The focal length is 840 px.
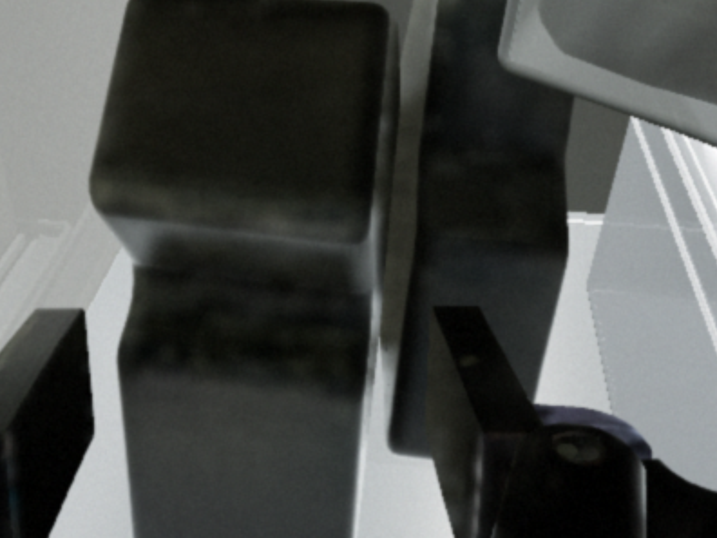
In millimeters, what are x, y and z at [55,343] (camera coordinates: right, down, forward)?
(-40, 10, 109)

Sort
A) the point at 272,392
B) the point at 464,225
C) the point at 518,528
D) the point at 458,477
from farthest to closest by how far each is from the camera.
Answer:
the point at 464,225, the point at 272,392, the point at 458,477, the point at 518,528

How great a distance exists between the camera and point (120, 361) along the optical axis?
133 millimetres

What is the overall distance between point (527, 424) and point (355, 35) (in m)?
0.062

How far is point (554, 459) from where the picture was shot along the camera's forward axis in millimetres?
81

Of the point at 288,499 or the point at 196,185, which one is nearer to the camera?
the point at 196,185

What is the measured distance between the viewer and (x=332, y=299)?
0.134m

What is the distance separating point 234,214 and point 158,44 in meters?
0.030

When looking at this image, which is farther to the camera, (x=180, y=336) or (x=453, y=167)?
(x=453, y=167)

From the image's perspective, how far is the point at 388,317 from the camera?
0.197m

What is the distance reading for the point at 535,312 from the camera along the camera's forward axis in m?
0.164

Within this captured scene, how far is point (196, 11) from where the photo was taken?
0.407 feet

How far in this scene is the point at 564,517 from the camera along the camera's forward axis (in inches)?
2.87

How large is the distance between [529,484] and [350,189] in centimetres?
5.0

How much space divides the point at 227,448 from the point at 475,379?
2.10 inches

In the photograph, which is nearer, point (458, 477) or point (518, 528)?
point (518, 528)

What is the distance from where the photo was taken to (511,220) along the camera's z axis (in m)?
0.162

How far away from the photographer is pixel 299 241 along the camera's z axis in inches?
4.59

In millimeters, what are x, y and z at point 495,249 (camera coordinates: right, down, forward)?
(26, -4, 160)

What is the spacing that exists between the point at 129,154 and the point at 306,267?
31 millimetres

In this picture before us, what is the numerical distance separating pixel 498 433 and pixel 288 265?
4.6 cm

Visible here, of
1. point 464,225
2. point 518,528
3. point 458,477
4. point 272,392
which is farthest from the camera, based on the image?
point 464,225

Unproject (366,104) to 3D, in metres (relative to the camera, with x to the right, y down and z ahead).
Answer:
(0.001, -0.023, 0.118)
